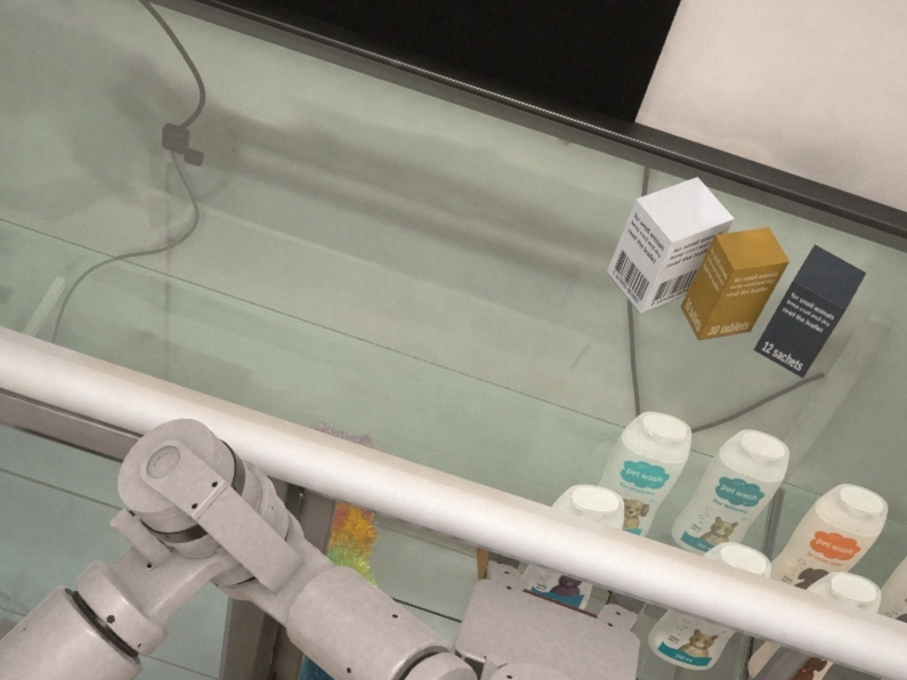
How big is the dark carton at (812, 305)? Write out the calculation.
Physical span ≈ 12.5 cm
Edge pixels: (779, 365), (840, 258)
Span in the image = √((840 - 779)² + (365 - 258)²) = 123 px
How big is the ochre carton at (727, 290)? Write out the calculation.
Physical span ≈ 12.8 cm
Edge pixels: (701, 339), (763, 228)
Span in the image = √((763 - 701)² + (339 - 228)²) = 127 px
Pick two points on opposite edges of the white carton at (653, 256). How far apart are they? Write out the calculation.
Physical span ≈ 13.6 cm
Edge pixels: (627, 297), (703, 183)
Span in the image = √((703 - 627)² + (297 - 183)²) = 137 px
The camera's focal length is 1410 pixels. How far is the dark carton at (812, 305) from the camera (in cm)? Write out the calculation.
Depth = focal length × physical span / span in the image = 1410 × 12.5 / 123 = 143.3 cm
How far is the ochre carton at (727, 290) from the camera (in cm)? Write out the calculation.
Depth = focal length × physical span / span in the image = 1410 × 12.8 / 127 = 142.1 cm
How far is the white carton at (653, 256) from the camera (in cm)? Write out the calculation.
Depth = focal length × physical span / span in the image = 1410 × 13.6 / 137 = 140.0 cm
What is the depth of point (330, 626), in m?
1.056
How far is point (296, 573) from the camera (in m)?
1.128
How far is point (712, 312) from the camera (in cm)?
137.3
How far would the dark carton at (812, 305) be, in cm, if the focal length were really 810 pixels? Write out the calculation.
Depth = focal length × physical span / span in the image = 810 × 12.5 / 123 = 82.3 cm
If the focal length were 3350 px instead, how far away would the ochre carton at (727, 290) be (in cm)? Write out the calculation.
Depth = focal length × physical span / span in the image = 3350 × 12.8 / 127 = 337.6 cm
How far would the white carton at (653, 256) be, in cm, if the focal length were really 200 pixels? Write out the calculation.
Depth = focal length × physical span / span in the image = 200 × 13.6 / 137 = 19.9 cm
